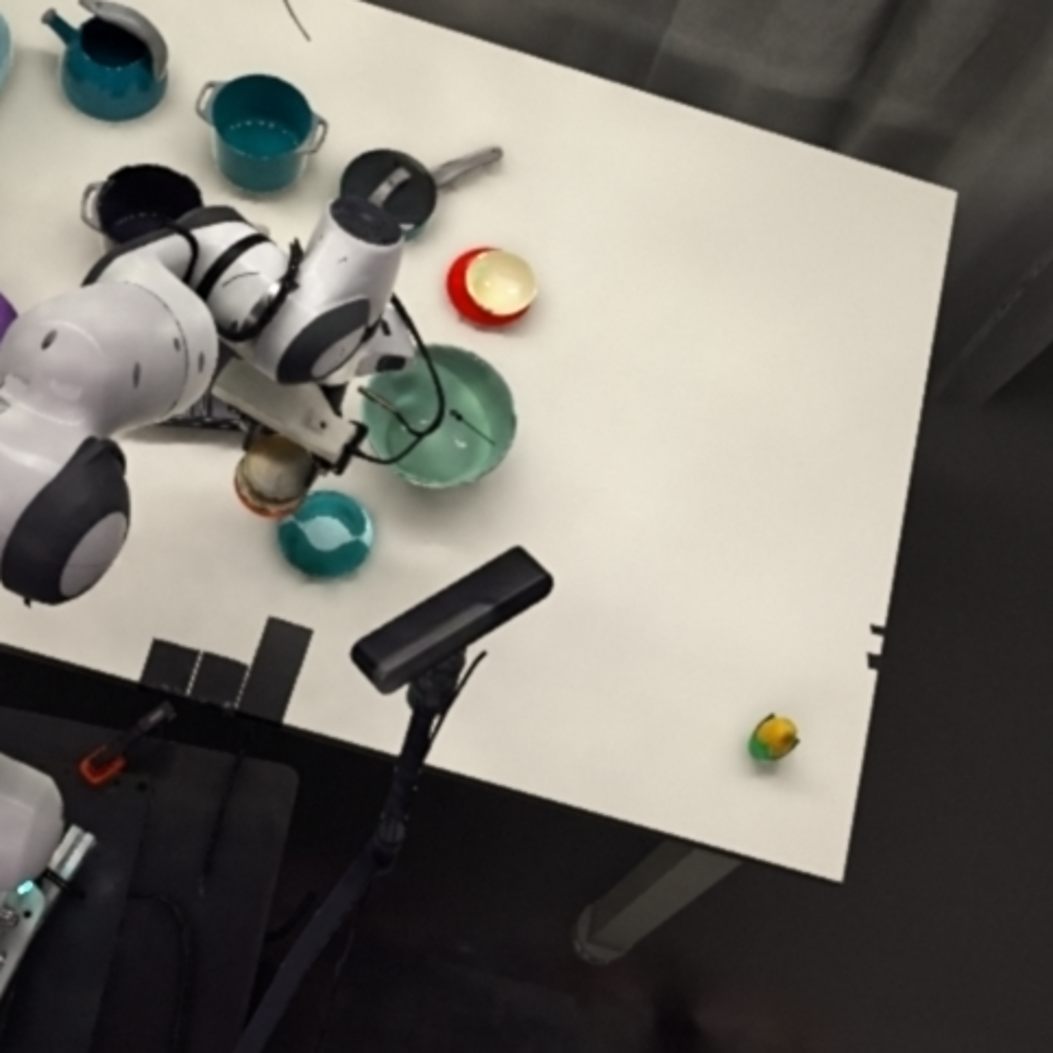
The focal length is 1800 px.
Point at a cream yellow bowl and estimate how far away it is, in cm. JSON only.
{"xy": [506, 273], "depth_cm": 209.4}
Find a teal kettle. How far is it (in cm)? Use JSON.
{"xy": [97, 79], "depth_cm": 203.2}
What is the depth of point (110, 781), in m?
1.83
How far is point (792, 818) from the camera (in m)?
1.93
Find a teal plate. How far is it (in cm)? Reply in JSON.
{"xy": [334, 546], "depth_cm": 193.3}
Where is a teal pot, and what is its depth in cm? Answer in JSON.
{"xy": [264, 144], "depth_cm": 210.9}
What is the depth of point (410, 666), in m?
1.42
